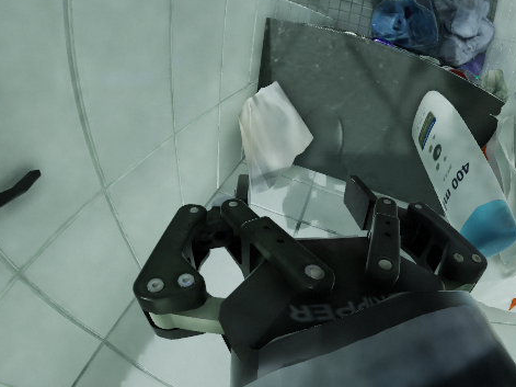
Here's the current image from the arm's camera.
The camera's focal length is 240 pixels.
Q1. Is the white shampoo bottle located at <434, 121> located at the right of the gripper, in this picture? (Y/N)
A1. Y

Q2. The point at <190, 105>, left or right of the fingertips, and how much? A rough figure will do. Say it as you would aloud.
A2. left by eight centimetres

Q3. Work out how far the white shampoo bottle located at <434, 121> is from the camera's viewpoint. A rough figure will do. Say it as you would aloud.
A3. twenty centimetres

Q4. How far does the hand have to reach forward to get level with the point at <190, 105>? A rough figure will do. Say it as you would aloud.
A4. five centimetres

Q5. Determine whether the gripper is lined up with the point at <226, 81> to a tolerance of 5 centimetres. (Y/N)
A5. N

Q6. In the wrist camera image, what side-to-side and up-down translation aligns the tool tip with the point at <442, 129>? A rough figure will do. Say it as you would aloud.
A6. right by fifteen centimetres, up by four centimetres

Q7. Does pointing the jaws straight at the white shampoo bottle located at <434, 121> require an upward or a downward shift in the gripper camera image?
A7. up

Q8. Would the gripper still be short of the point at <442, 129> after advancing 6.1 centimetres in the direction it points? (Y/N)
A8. N

